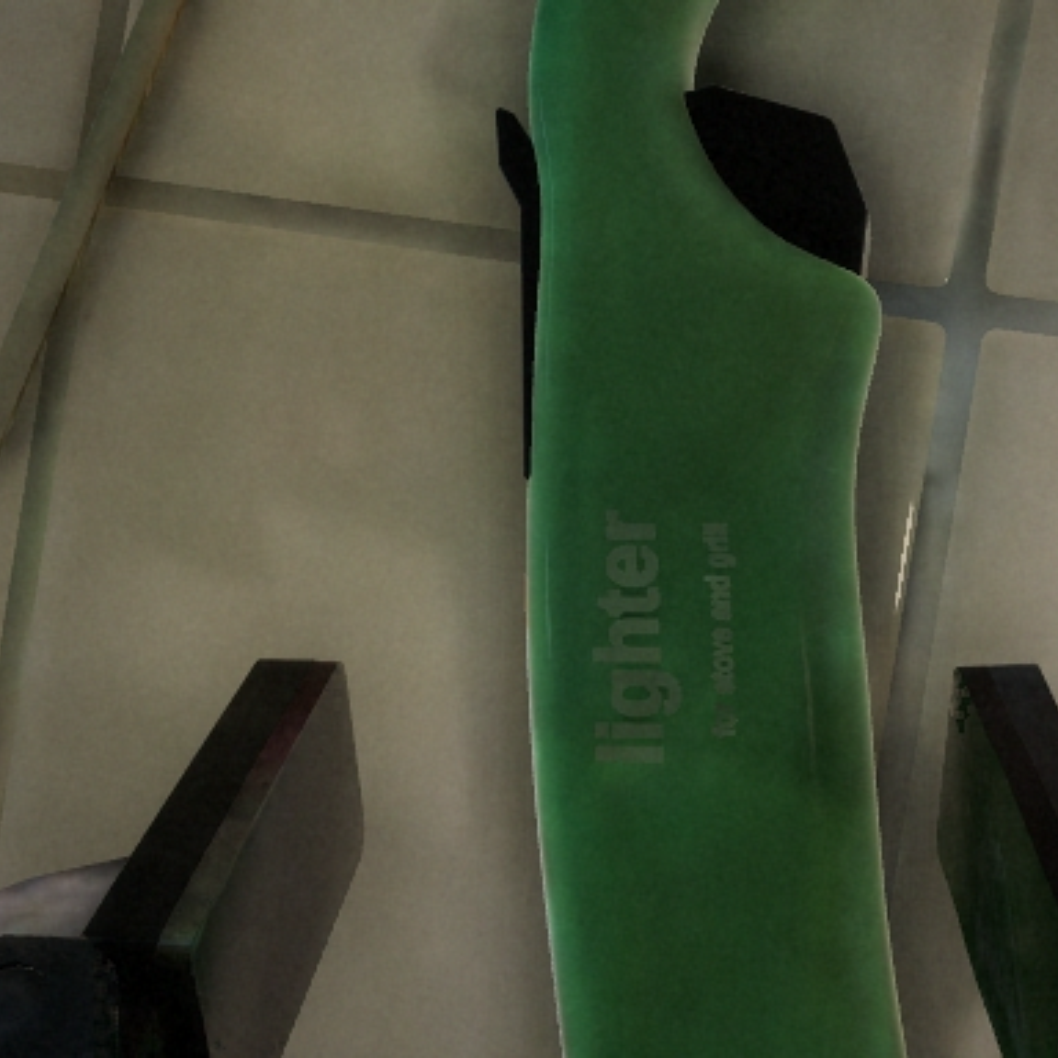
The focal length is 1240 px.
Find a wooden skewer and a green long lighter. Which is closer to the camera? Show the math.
Wooden skewer: at (133, 81), depth ≈ 15.6 cm
Green long lighter: at (745, 935), depth ≈ 12.0 cm
Compare the depths: 12.0 < 15.6
Closer to the camera: green long lighter
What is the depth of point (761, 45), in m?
0.146
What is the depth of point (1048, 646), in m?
0.140
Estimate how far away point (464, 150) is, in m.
0.151
